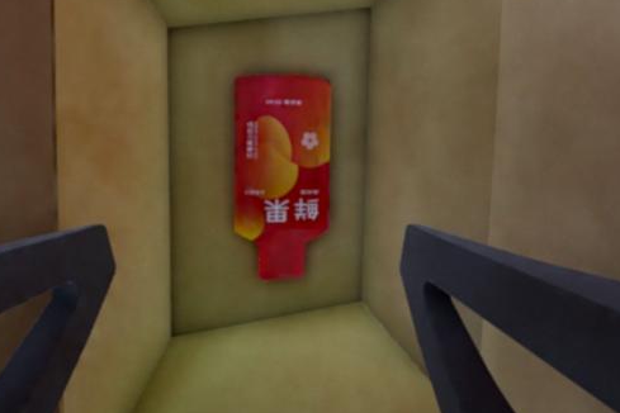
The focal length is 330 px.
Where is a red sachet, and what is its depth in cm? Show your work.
Location: (268, 179)
Edge pixels: (282, 75), (282, 278)
Size in the image = 278 − 75 = 203 px
Real size ≈ 14.1 cm
Depth = focal length × real size / size in the image = 330 × 14.1 / 203 = 22.9 cm
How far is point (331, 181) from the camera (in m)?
0.25
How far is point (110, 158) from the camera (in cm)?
14.4
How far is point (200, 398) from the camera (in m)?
0.17
